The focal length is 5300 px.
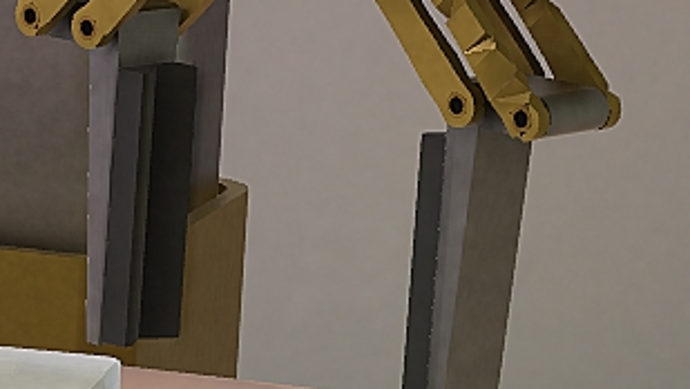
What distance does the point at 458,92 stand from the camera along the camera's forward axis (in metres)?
1.197

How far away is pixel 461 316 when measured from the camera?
47.74 inches

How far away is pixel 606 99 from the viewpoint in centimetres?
120.3

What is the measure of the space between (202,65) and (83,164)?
3.89 inches

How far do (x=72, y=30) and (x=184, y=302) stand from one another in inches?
19.89

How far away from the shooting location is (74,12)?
1.274 meters

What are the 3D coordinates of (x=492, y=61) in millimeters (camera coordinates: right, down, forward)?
(33, -30, 1190)

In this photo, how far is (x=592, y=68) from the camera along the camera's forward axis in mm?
1209

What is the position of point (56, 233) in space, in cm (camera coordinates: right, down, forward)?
(-9.3, 1.3, 171.1)

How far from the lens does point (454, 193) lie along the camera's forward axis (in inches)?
47.50

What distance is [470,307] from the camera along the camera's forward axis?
1215mm

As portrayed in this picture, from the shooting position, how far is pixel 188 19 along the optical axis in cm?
128.2

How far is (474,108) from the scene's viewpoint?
119.5 cm

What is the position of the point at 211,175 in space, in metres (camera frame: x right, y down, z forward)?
(-0.046, -0.006, 1.819)
